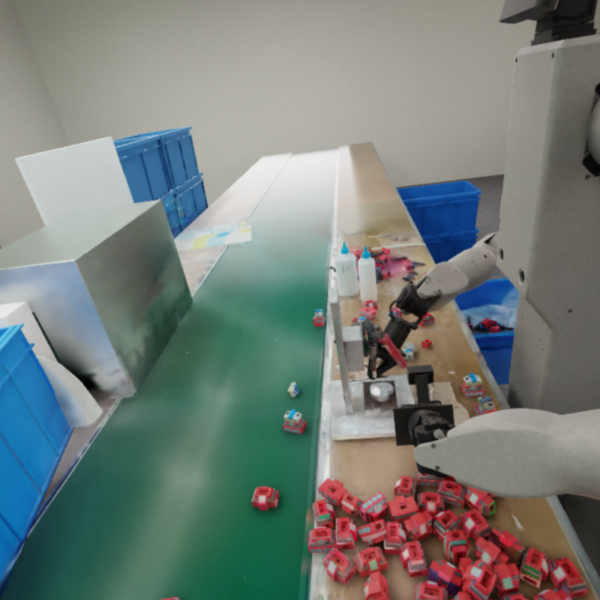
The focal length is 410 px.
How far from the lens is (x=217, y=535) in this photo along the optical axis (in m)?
0.75

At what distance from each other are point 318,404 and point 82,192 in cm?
137.9

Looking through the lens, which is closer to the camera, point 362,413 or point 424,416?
point 424,416

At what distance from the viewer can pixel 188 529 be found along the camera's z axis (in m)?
0.77

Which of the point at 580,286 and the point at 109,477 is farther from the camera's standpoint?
the point at 109,477

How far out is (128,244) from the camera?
4.019 ft

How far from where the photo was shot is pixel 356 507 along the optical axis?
712 millimetres

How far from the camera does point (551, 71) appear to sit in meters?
0.63

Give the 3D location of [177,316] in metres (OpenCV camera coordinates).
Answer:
(-0.445, 0.062, 1.504)

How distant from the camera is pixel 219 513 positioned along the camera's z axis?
0.79 m

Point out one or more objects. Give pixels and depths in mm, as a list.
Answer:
- press [346, 424]: 922 mm

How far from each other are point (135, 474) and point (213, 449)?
17.5cm

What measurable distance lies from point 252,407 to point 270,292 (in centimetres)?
69.2

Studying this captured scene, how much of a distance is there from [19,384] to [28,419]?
3.23 inches

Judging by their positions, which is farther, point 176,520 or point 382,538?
point 176,520

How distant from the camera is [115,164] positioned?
2.01m

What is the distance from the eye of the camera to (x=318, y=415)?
1.00 metres

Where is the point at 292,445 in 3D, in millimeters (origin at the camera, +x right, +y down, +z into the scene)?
(-15, 331, 921)
